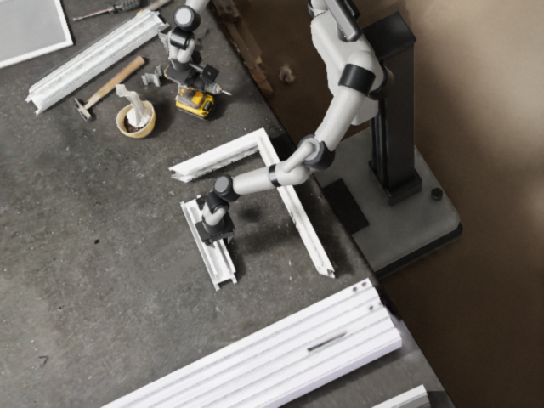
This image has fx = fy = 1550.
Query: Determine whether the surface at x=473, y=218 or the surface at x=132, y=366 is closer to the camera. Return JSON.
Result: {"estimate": "surface at x=132, y=366"}
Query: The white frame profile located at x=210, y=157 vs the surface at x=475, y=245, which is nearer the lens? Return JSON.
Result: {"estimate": "white frame profile located at x=210, y=157"}
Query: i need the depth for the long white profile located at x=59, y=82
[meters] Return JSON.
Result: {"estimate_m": 4.74}
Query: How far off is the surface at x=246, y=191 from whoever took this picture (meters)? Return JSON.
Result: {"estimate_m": 4.21}
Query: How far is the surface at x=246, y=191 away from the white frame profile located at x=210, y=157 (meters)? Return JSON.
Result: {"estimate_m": 0.35}
